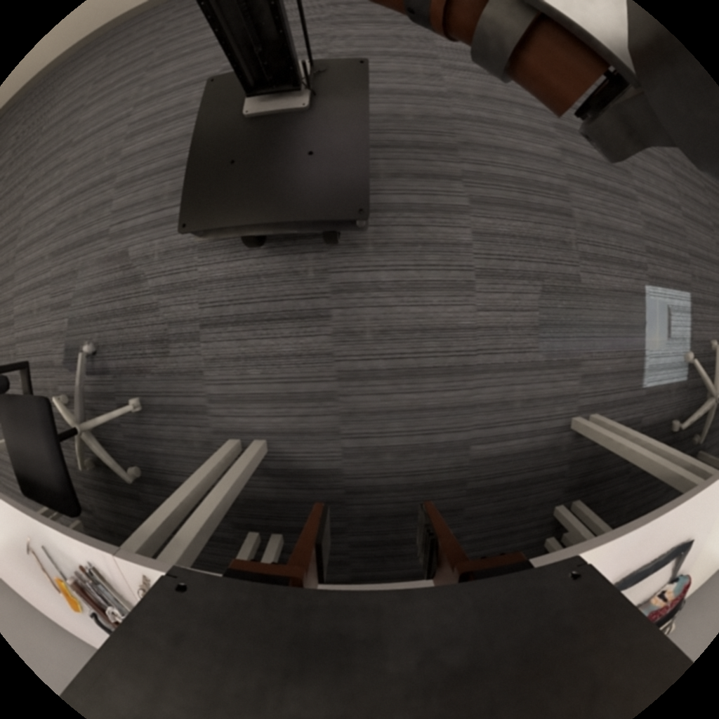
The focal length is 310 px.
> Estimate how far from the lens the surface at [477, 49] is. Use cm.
7.1cm
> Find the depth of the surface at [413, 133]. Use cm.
95.0cm
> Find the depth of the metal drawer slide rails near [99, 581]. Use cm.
33.9cm
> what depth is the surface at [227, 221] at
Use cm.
62.7cm
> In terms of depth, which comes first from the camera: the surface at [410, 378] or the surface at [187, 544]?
the surface at [187, 544]
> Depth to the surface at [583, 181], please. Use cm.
96.0cm
